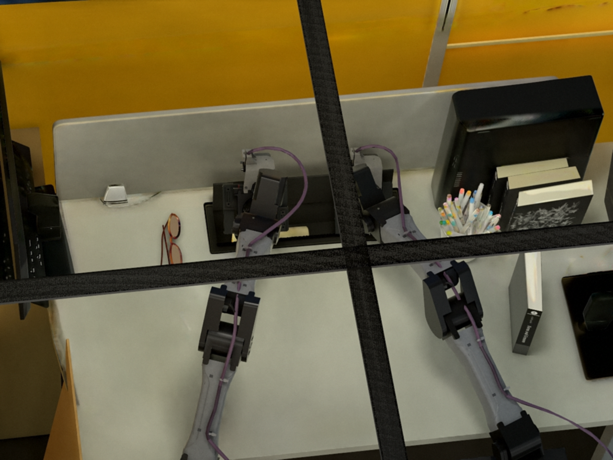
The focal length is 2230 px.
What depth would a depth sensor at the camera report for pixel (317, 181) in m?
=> The depth of pixel (317, 181) is 4.48 metres.
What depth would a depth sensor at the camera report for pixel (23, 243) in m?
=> The depth of pixel (23, 243) is 4.07 metres.
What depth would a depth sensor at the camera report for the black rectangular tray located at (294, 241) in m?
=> The depth of the black rectangular tray located at (294, 241) is 4.48 metres.
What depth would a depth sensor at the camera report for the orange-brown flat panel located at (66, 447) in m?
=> The depth of the orange-brown flat panel located at (66, 447) is 4.32 metres.
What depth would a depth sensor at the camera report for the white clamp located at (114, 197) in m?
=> The depth of the white clamp located at (114, 197) is 4.47 metres.
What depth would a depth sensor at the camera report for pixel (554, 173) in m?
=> The depth of pixel (554, 173) is 4.38 metres.
